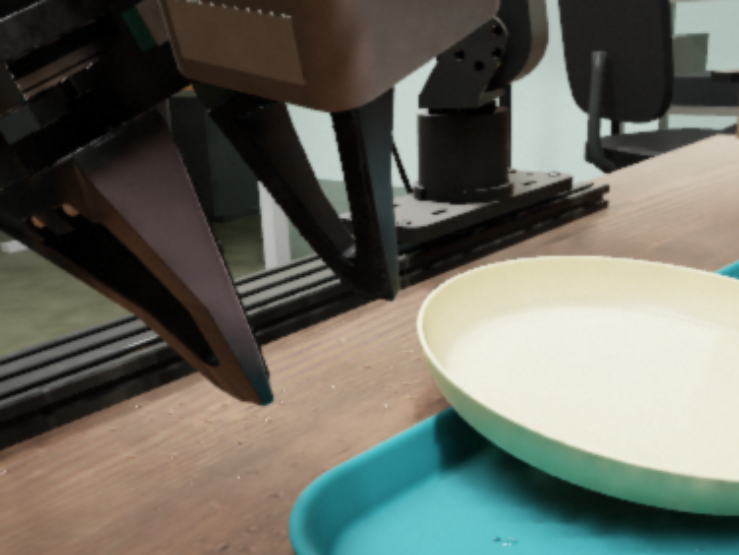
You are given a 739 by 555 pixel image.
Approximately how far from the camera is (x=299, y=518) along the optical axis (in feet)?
0.889

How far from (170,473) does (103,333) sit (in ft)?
0.421

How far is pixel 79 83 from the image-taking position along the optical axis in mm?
182

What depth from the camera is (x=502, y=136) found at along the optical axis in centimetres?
61.4

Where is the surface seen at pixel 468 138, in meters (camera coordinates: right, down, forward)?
(0.064, -0.091, 0.603)

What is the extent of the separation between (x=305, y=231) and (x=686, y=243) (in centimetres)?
45.5

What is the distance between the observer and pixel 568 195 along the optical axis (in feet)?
2.333

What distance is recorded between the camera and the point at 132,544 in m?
0.295

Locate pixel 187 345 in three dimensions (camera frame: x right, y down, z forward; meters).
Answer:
(-0.044, 0.017, 0.214)

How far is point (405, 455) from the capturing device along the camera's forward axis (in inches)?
12.61

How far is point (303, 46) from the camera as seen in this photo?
125 millimetres

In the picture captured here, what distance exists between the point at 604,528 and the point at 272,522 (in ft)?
0.362

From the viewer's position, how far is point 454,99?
1.926 feet

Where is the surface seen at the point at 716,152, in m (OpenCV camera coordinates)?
(0.360, -0.129, 0.977)

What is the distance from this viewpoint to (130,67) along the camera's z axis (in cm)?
16.9

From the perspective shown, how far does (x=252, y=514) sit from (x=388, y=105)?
0.536ft
